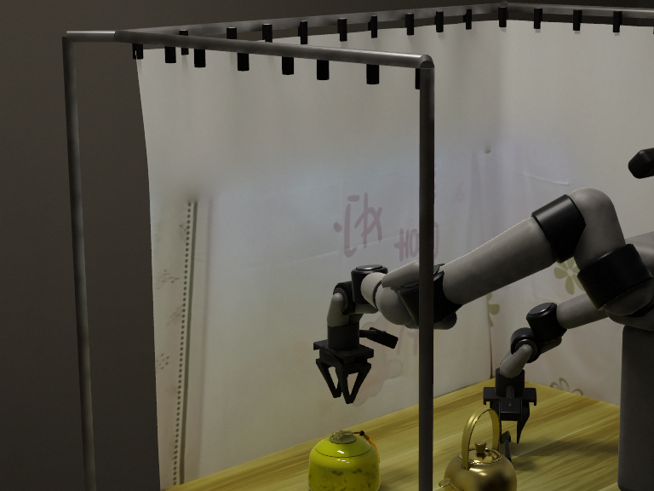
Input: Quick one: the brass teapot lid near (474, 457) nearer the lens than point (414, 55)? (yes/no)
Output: No
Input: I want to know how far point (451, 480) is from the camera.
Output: 254cm
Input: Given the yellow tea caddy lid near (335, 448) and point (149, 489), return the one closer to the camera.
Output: The yellow tea caddy lid near (335, 448)
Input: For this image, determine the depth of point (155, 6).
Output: 373cm
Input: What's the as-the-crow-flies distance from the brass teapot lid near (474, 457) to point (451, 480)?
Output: 6cm
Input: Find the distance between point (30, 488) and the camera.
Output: 369cm
